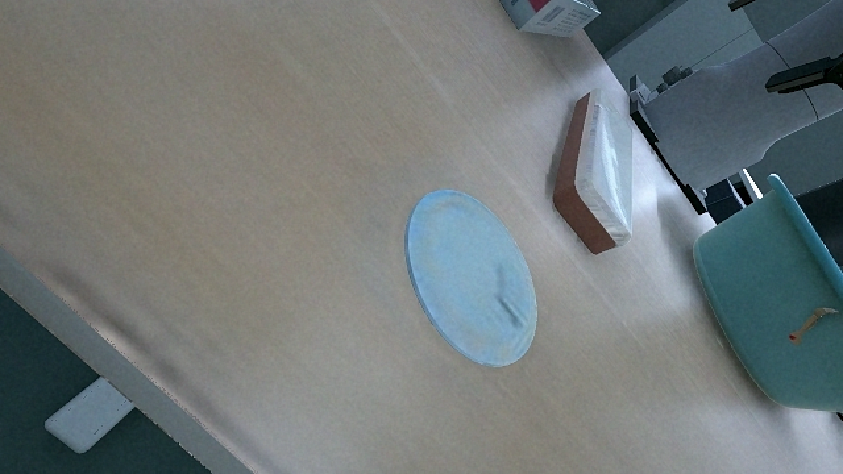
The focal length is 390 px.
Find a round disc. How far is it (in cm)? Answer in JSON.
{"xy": [445, 252], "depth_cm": 13.2}
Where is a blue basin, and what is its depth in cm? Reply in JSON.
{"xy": [758, 282], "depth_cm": 31.7}
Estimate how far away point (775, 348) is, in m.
0.310
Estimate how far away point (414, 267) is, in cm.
12.0
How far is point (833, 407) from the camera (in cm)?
31.3
